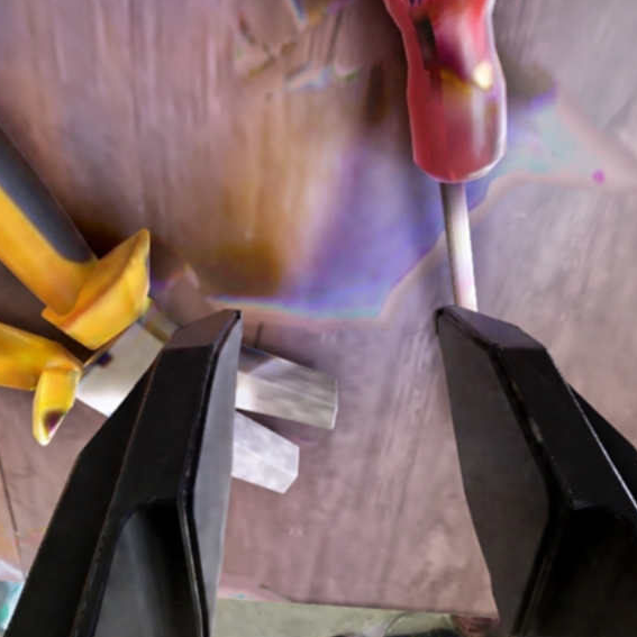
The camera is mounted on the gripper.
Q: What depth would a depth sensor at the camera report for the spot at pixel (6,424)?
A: 19.9cm
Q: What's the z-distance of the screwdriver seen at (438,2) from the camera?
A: 11.1cm
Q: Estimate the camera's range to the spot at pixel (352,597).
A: 24.5cm
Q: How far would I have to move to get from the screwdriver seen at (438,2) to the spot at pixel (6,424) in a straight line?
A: 17.8cm
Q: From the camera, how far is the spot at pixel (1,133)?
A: 14.0cm
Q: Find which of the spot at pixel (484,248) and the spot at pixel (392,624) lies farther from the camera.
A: the spot at pixel (392,624)
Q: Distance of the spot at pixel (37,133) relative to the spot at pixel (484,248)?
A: 11.7cm
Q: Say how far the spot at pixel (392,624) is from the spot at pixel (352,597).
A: 149.7cm
